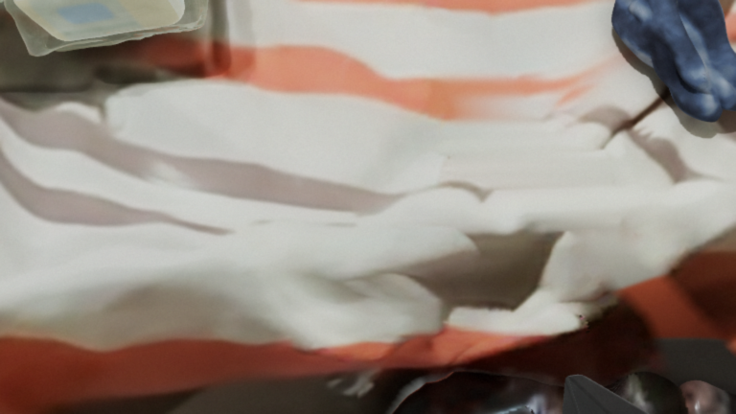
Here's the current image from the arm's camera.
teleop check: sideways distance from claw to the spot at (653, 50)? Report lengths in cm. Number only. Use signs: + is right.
+12.7
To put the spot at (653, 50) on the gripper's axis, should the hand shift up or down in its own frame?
up
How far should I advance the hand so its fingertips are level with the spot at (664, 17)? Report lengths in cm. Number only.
15.9
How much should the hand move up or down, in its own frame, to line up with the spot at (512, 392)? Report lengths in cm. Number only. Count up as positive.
-11.9
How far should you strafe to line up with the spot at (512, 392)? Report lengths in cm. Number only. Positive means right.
+7.5
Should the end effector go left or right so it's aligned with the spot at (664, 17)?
right
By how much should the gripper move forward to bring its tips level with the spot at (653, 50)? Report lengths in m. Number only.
0.165
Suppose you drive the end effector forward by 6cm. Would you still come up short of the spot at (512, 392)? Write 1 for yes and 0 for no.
1
